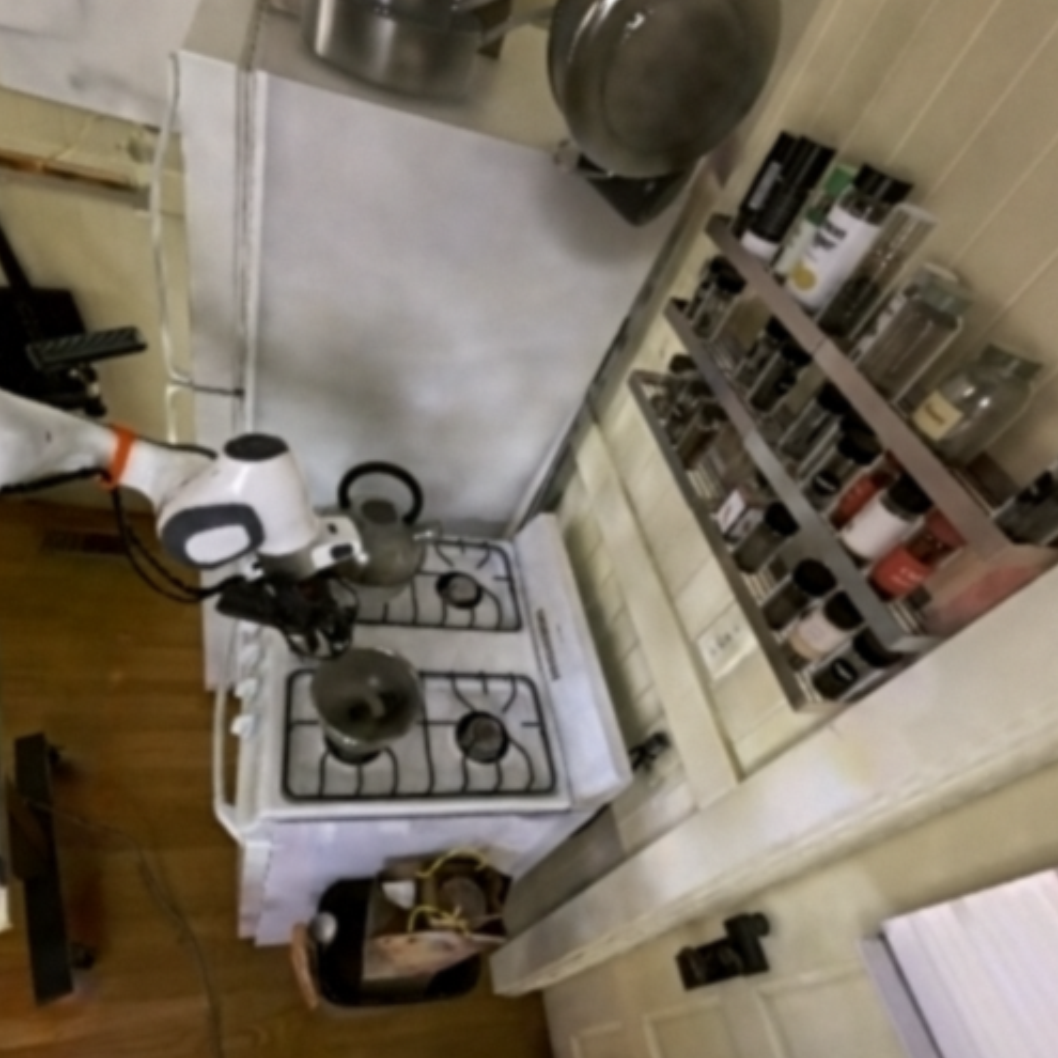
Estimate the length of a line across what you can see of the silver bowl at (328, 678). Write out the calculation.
Physical size ≈ 17.9 cm
Edges: (318, 724), (415, 669)
Size in the image = sqrt((415 - 318)^2 + (724 - 669)^2) = 112 px
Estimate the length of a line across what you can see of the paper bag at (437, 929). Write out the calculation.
Physical size ≈ 25.2 cm
Edges: (367, 918), (506, 940)
Size in the image = sqrt((506 - 367)^2 + (940 - 918)^2) = 141 px
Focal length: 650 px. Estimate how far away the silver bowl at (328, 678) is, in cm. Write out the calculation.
Depth = focal length * physical size / size in the image = 650 * 17.9 / 112 = 103.9 cm
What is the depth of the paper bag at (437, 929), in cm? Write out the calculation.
Depth = focal length * physical size / size in the image = 650 * 25.2 / 141 = 116.2 cm
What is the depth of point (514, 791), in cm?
108.6
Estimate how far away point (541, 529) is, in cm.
139.0
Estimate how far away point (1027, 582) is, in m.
0.57
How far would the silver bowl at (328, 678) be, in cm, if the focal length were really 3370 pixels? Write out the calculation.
Depth = focal length * physical size / size in the image = 3370 * 17.9 / 112 = 538.6 cm
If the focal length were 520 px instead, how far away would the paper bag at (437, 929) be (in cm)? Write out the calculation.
Depth = focal length * physical size / size in the image = 520 * 25.2 / 141 = 92.9 cm
